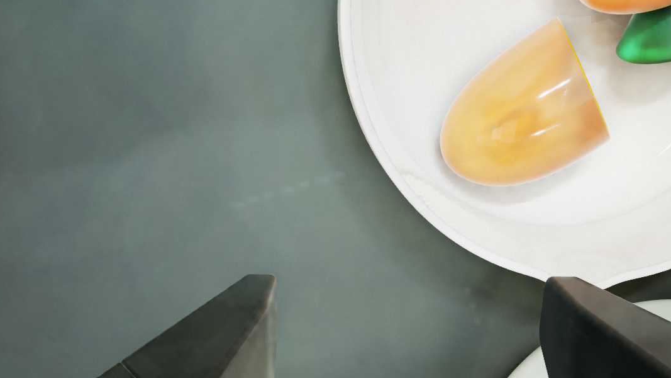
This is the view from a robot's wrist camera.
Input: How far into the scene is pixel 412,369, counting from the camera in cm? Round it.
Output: Depth: 20 cm.
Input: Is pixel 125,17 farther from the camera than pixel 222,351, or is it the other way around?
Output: Pixel 125,17 is more distant.
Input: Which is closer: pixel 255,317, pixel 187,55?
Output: Pixel 255,317 is the nearer one.
